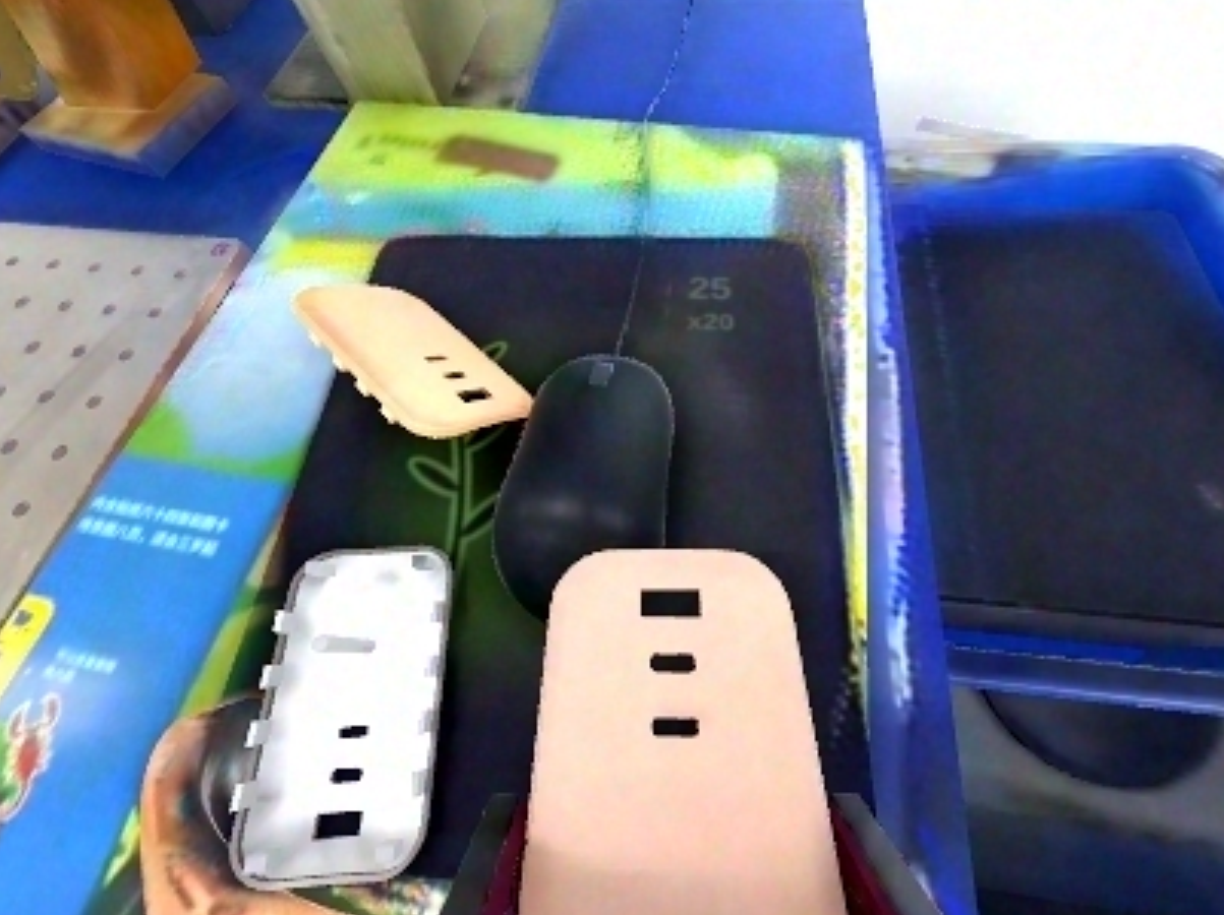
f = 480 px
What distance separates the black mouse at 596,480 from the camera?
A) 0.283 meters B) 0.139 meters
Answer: B) 0.139 meters
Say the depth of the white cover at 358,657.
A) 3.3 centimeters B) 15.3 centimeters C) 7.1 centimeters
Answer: B) 15.3 centimeters
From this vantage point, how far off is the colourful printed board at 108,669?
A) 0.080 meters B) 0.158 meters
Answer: B) 0.158 meters
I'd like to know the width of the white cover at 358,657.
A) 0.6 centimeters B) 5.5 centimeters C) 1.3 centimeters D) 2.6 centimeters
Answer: B) 5.5 centimeters
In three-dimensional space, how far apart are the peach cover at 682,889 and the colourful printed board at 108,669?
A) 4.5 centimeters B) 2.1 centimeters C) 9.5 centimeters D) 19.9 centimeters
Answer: D) 19.9 centimeters
